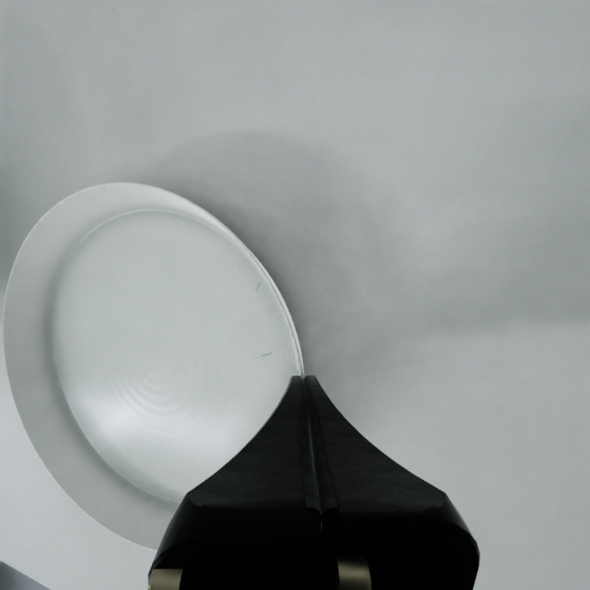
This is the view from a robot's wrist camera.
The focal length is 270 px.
**Question:** Estimate how far from the lens the point at [532, 102] is.
**Answer:** 10.4 cm

**Question:** Estimate how far from the lens the point at [34, 529] is.
**Answer:** 25.7 cm

**Question:** Estimate how far from the lens the point at [283, 165] is.
**Answer:** 13.7 cm

**Question:** Estimate how far from the lens the point at [265, 193] is.
**Answer:** 14.2 cm

